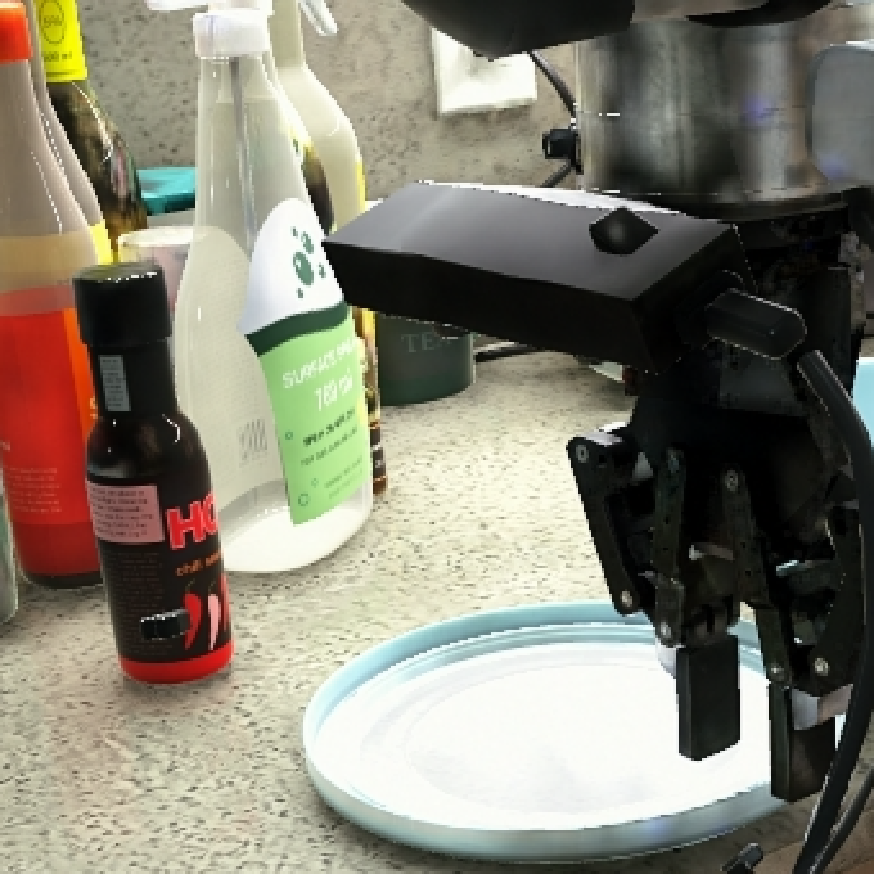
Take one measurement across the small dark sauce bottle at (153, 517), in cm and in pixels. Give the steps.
Real size ≈ 13.0 cm
Edges: (128, 347), (179, 683)
Size in the image = √((179 − 128)² + (683 − 347)²) = 340 px
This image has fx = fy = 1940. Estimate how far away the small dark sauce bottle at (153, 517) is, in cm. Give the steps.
Distance from the camera = focal length × real size ÷ size in the image = 1940 × 13.0 ÷ 340 = 74.2 cm
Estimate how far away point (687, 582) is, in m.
0.586
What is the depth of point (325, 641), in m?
0.785
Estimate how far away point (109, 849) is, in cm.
62.8
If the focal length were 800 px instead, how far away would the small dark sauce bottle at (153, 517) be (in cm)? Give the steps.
Distance from the camera = focal length × real size ÷ size in the image = 800 × 13.0 ÷ 340 = 30.6 cm
